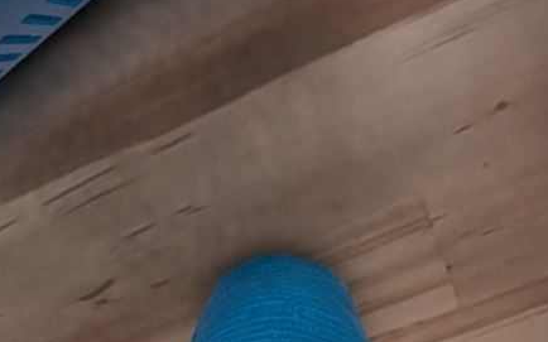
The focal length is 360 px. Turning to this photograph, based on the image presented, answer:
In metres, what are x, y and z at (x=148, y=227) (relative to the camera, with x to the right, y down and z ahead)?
(-0.038, 0.018, 0.109)

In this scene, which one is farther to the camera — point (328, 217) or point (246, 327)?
point (328, 217)

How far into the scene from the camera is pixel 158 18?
0.095m

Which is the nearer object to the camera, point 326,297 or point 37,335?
point 326,297

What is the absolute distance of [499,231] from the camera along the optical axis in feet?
0.352

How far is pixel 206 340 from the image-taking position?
79 mm

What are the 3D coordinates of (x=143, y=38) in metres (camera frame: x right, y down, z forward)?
(-0.035, -0.035, 0.096)

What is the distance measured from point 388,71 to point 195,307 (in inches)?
3.64

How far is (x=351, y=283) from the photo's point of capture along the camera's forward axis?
0.112 meters

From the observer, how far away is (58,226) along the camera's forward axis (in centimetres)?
10.9

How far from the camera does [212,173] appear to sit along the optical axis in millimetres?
105

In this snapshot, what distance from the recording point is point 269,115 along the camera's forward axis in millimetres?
101

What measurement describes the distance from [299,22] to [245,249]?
66 mm

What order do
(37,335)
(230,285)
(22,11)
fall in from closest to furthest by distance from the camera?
(22,11), (230,285), (37,335)

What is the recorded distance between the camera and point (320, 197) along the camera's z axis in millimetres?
106

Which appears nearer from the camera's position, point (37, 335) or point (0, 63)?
point (0, 63)

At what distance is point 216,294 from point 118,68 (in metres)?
0.067

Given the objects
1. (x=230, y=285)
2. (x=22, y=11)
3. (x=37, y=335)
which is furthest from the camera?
(x=37, y=335)

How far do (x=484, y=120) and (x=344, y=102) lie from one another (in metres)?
0.039

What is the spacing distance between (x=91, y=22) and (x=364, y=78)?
0.074 m

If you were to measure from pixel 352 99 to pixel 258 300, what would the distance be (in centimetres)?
5.8

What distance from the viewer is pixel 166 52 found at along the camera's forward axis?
97 mm

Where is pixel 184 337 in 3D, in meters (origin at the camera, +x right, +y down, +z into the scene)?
(-0.030, 0.056, 0.118)
